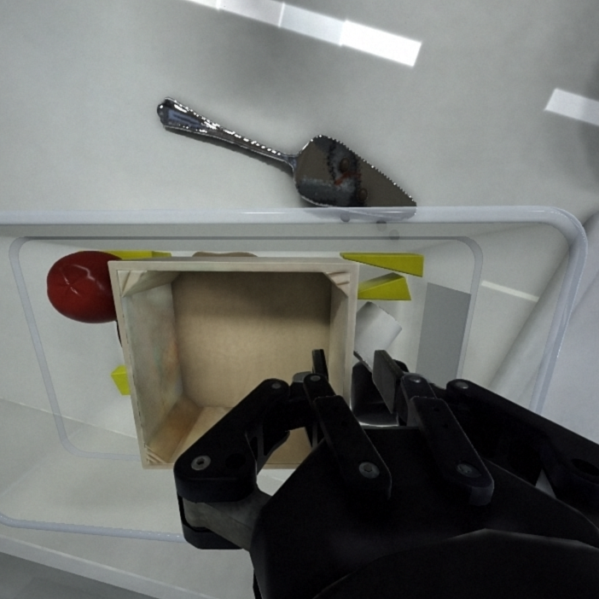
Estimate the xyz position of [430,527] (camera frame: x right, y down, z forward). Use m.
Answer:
(0.030, 0.053, 0.058)

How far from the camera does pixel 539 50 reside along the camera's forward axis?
0.189 meters

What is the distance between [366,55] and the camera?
19.4 cm

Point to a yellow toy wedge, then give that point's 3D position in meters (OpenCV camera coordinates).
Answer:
[398, 286], at (0.075, -0.010, 0.196)

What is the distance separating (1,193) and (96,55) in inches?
5.95

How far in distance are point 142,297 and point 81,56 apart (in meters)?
0.211

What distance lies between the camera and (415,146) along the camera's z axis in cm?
20.5

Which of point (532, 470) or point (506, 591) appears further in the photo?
point (532, 470)

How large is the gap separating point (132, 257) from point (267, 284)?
0.113 m

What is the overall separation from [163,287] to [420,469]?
0.180 metres

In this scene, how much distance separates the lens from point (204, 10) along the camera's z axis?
192mm

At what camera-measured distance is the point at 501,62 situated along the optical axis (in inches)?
7.53

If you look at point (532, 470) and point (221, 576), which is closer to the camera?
point (532, 470)

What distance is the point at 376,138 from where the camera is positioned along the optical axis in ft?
0.674

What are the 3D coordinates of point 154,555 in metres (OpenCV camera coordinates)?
(-0.117, 0.205, 0.194)

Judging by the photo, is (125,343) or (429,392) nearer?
(429,392)

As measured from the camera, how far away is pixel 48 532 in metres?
0.188

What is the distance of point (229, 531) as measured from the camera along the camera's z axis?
0.067m

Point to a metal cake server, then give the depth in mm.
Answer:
[315,167], 199 mm
